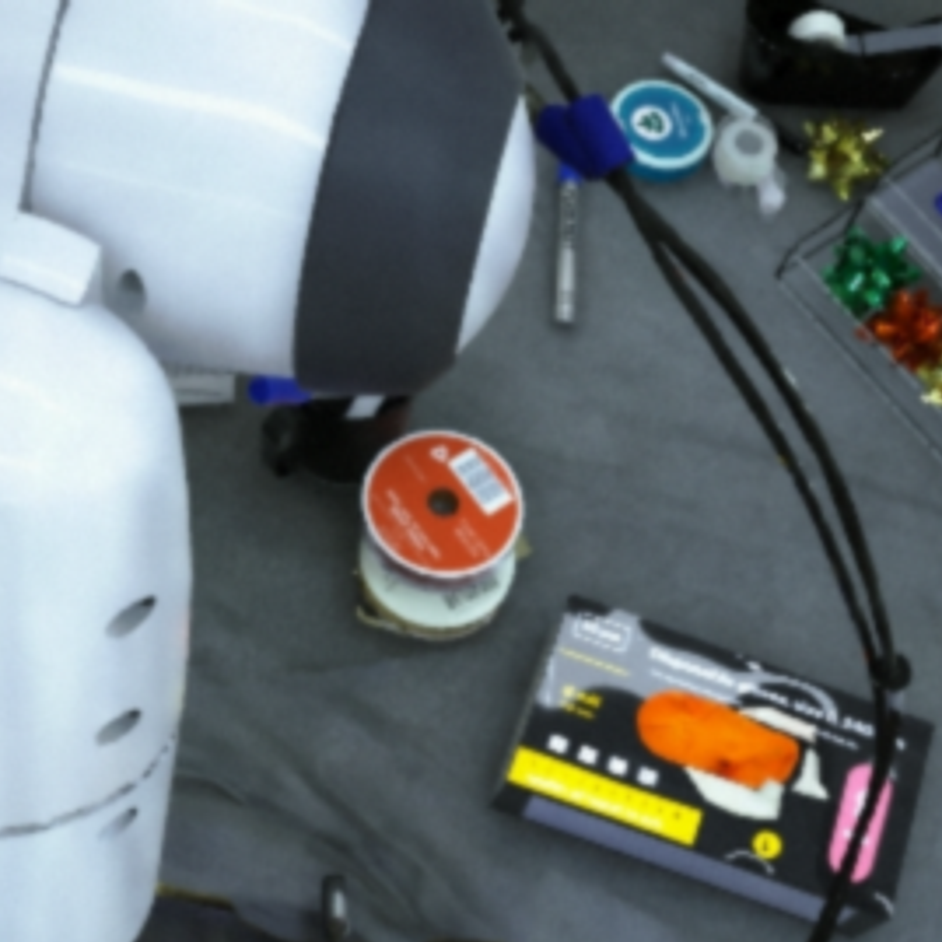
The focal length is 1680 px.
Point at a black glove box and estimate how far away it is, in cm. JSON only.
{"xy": [772, 779], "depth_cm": 101.1}
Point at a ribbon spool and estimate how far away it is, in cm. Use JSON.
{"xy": [471, 499], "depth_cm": 103.7}
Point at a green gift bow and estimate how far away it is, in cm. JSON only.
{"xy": [859, 278], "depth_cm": 117.6}
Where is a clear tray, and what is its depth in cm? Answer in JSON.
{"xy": [912, 204], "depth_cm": 118.0}
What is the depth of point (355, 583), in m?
1.08
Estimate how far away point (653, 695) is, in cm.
101.7
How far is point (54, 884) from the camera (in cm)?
41.0
